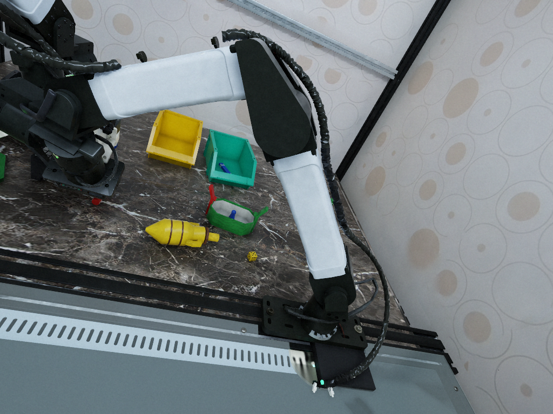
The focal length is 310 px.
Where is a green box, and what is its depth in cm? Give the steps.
Pixel: (243, 219)
Edges: (209, 203), (256, 222)
Size in the image = sqrt((256 - 209)^2 + (222 - 203)^2) = 51 px
Real size ≈ 11.3 cm
Depth = focal length * real size / size in the image = 310 * 11.3 / 51 = 68.7 cm
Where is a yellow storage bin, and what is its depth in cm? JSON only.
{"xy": [171, 142], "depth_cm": 89.8}
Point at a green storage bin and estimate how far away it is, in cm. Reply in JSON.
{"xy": [219, 151], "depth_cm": 93.3}
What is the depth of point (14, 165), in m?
0.589
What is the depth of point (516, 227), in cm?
59.3
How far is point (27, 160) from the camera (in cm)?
61.3
